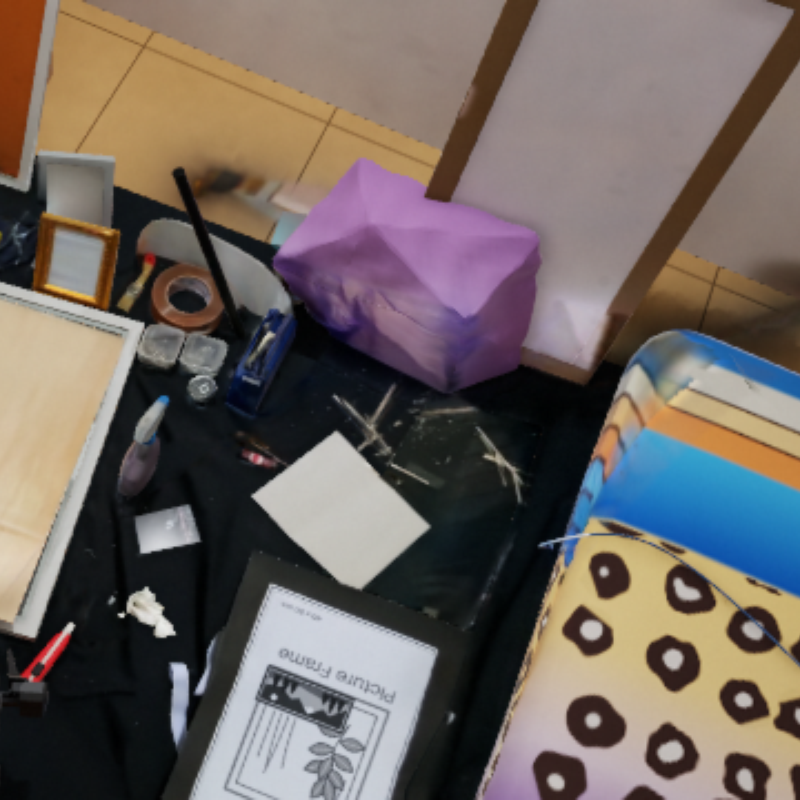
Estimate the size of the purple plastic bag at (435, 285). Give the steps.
Actual span ≈ 45.8 cm
Edge pixels: (304, 220), (528, 332)
Apparent span = √((528 − 304)² + (332 − 220)²) = 250 px
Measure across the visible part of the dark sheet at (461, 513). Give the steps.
Actual span ≈ 21.4 cm
Edge pixels: (393, 490), (508, 529)
Apparent span = √((508 − 393)² + (529 − 490)²) = 121 px
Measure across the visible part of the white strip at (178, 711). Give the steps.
Actual span ≈ 13.8 cm
Edge pixels: (178, 665), (178, 753)
Apparent span = 753 − 665 = 88 px
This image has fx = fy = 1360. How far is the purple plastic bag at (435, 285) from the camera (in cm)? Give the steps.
Distance from the camera = focal length × actual span ÷ apparent span = 1360 × 45.8 ÷ 250 = 249.2 cm
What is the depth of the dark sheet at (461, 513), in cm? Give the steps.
Distance from the camera = focal length × actual span ÷ apparent span = 1360 × 21.4 ÷ 121 = 240.5 cm
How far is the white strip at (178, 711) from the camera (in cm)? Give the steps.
Distance from the camera = focal length × actual span ÷ apparent span = 1360 × 13.8 ÷ 88 = 213.3 cm
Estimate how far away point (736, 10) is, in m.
1.917
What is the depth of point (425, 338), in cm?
238.6
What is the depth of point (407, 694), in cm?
225.4
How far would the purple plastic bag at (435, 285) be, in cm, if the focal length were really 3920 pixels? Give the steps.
Distance from the camera = focal length × actual span ÷ apparent span = 3920 × 45.8 ÷ 250 = 718.1 cm
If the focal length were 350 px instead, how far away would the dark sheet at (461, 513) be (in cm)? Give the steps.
Distance from the camera = focal length × actual span ÷ apparent span = 350 × 21.4 ÷ 121 = 61.9 cm
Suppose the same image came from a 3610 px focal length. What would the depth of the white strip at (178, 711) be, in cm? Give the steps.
Distance from the camera = focal length × actual span ÷ apparent span = 3610 × 13.8 ÷ 88 = 566.1 cm
